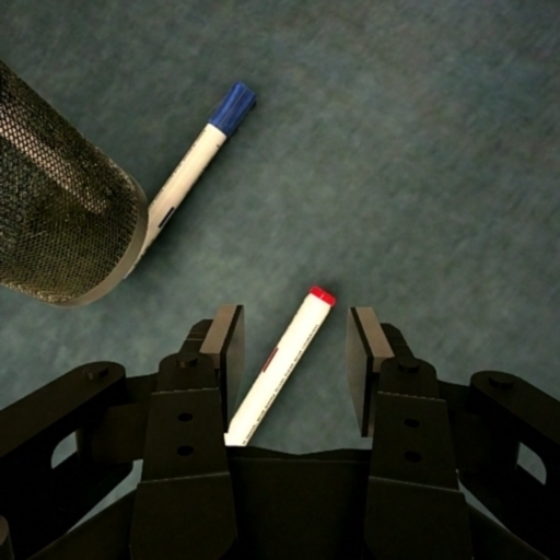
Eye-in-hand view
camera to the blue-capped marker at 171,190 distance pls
Around 32.1 centimetres.
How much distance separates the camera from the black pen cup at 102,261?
Around 24.1 centimetres.
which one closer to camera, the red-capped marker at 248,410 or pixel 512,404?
Pixel 512,404.
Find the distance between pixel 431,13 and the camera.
Around 30.3 centimetres.
